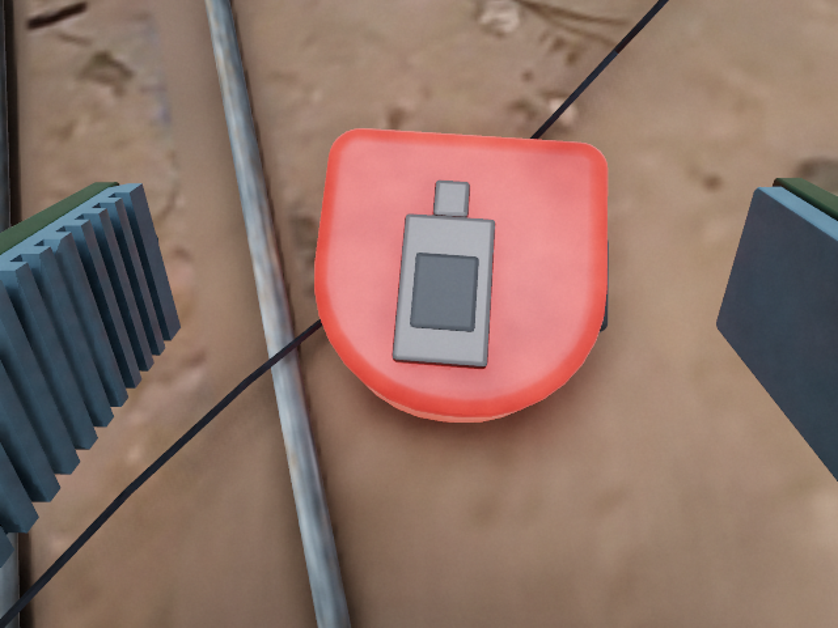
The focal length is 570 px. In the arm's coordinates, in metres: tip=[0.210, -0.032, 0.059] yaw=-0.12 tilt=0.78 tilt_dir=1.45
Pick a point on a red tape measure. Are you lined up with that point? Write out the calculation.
Red tape measure: at (461, 291)
Going straight down, the gripper lands at: (439, 317)
Offset right in the image ≈ 0.005 m
Offset up in the image ≈ 0.006 m
Image right, in the arm's axes = (cos(yaw), sin(yaw)) = (cos(-0.12), sin(-0.12)) = (0.993, -0.120)
Image up, in the arm's axes = (-sin(yaw), cos(yaw)) = (0.120, 0.993)
Move = offset right × image right + offset up × image up = 0.005 × (0.993, -0.120) + 0.006 × (0.120, 0.993) = (0.006, 0.005) m
Target = tip + move = (0.210, -0.032) + (0.006, 0.005) = (0.216, -0.027) m
Length of the move = √(0.006² + 0.005²) = 0.008 m
Lined up (within 0.02 m)? 0.008 < 0.02, so yes
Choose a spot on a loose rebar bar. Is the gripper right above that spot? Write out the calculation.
Loose rebar bar: at (237, 115)
Going straight down, the gripper lands at: (439, 317)
Offset right in the image ≈ -0.060 m
Offset up in the image ≈ 0.070 m
Image right, in the arm's axes = (cos(yaw), sin(yaw)) = (cos(-0.12), sin(-0.12)) = (0.993, -0.120)
Image up, in the arm's axes = (-sin(yaw), cos(yaw)) = (0.120, 0.993)
Move = offset right × image right + offset up × image up = -0.060 × (0.993, -0.120) + 0.070 × (0.120, 0.993) = (-0.051, 0.077) m
Target = tip + move = (0.210, -0.032) + (-0.051, 0.077) = (0.159, 0.045) m
Length of the move = √((-0.051)² + 0.077²) = 0.092 m
Lined up (within 0.02 m)? 0.092 ≥ 0.02, so no
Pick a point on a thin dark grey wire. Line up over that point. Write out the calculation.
Thin dark grey wire: at (110, 510)
Going straight down, the gripper lands at: (439, 317)
Offset right in the image ≈ -0.073 m
Offset up in the image ≈ -0.041 m
Image right, in the arm's axes = (cos(yaw), sin(yaw)) = (cos(-0.12), sin(-0.12)) = (0.993, -0.120)
Image up, in the arm's axes = (-sin(yaw), cos(yaw)) = (0.120, 0.993)
Move = offset right × image right + offset up × image up = -0.073 × (0.993, -0.120) + (-0.041) × (0.120, 0.993) = (-0.077, -0.032) m
Target = tip + move = (0.210, -0.032) + (-0.077, -0.032) = (0.133, -0.064) m
Length of the move = √((-0.077)² + (-0.032)²) = 0.083 m
Lined up before the move (within 0.02 m)? 0.083 ≥ 0.02, so no
